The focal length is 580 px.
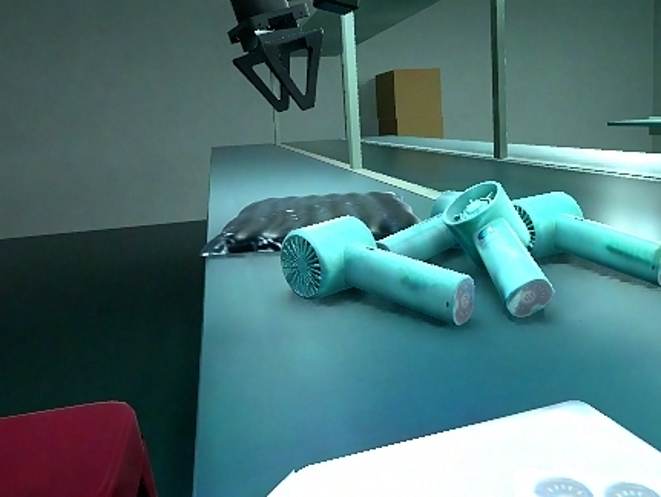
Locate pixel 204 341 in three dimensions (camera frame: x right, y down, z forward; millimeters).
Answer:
(-76, 55, 371)

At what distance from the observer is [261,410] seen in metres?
0.280

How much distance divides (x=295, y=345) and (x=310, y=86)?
324 mm

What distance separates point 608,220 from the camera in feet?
2.087

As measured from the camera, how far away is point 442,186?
1012 millimetres

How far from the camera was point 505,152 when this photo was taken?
146.9 centimetres

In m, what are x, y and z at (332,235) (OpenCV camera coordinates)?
(0.002, -0.011, 0.422)

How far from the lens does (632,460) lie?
21.0cm

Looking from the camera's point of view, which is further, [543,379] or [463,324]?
[463,324]

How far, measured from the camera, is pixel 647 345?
31.0 cm

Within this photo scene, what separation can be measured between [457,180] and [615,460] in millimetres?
910

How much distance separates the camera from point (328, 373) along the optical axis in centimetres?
31.2

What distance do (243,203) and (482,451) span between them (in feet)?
2.561

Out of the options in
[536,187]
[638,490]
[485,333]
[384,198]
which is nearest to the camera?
[638,490]

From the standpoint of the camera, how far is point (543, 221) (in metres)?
0.470

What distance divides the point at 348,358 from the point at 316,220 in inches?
13.55
